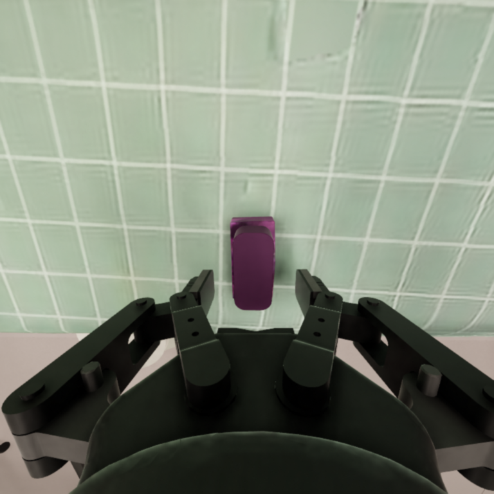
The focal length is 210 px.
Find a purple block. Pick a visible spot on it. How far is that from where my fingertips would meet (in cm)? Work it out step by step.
Where the fingertips would meet: pixel (254, 283), depth ≈ 15.2 cm
Purple block: pixel (256, 282), depth ≈ 14.2 cm
Forward = object depth - fingertip depth = 14.2 - 15.2 = -1.0 cm
Right of the fingertips ≈ 0.1 cm
Down from the fingertips ≈ -0.2 cm
Total distance = √(forward² + right² + down²) = √((-1.0)² + 0.1² + (-0.2)²) = 1.0 cm
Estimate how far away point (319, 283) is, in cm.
13.4
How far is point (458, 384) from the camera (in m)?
0.06
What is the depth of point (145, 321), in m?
0.10
